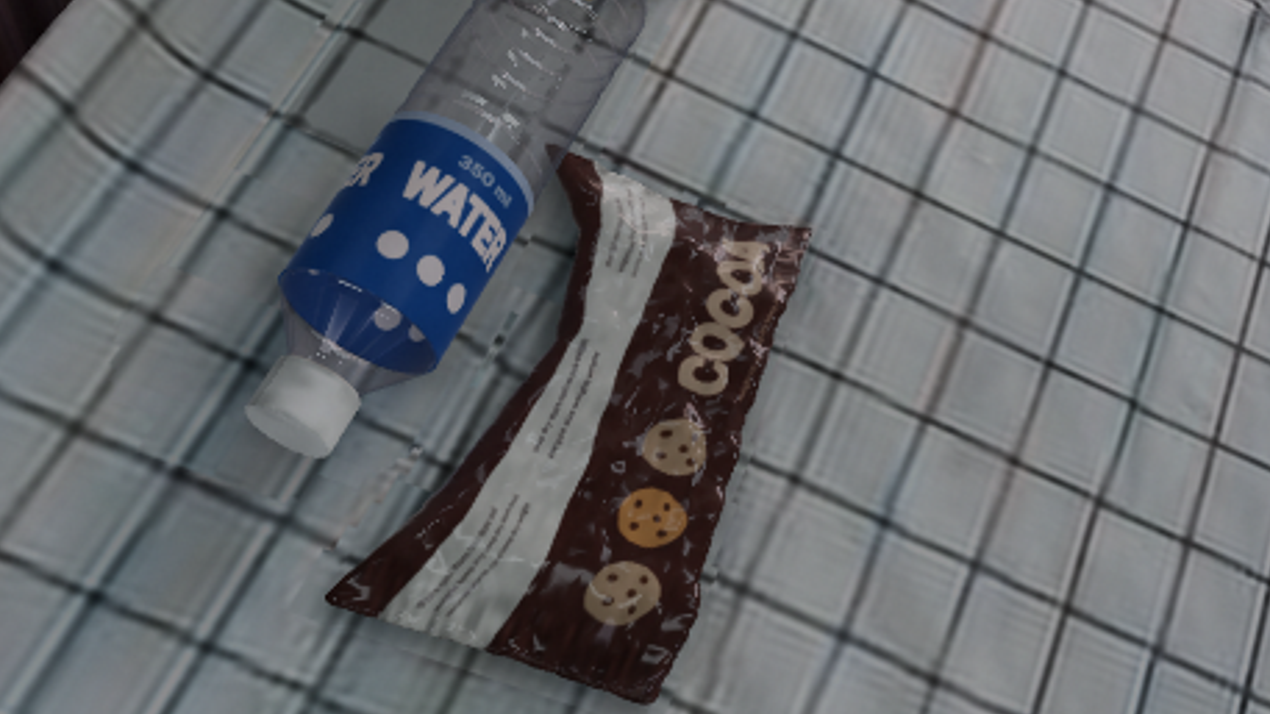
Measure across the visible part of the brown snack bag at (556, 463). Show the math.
Physical size ≈ 18.7 cm
Endpoints: (495, 655), (645, 188)
Apparent size = √((645 − 495)² + (655 − 188)²) = 490 px
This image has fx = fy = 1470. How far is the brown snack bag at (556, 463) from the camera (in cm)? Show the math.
Distance from the camera = focal length × physical size / apparent size = 1470 × 18.7 / 490 = 56.1 cm
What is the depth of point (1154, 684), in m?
0.550
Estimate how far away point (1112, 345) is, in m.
0.610
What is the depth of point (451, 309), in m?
0.504
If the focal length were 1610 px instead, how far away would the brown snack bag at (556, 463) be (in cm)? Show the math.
Distance from the camera = focal length × physical size / apparent size = 1610 × 18.7 / 490 = 61.4 cm
